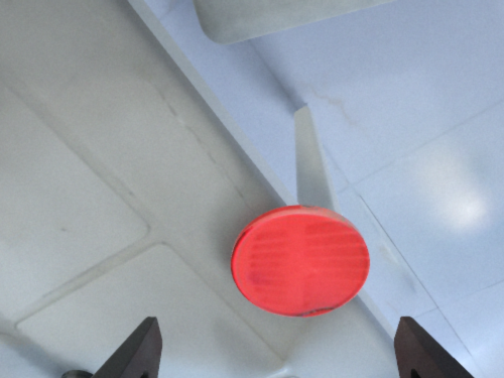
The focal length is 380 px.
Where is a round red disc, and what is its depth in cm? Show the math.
Position in the image: (296, 258)
Opposite edges: (230, 261), (369, 261)
Size in the image = 369 - 230 = 139 px
Physical size: about 5.0 cm
Depth = focal length * physical size / size in the image = 380 * 5.0 / 139 = 13.7 cm
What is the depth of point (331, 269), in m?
0.137
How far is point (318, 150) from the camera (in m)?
0.640
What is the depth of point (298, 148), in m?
0.677
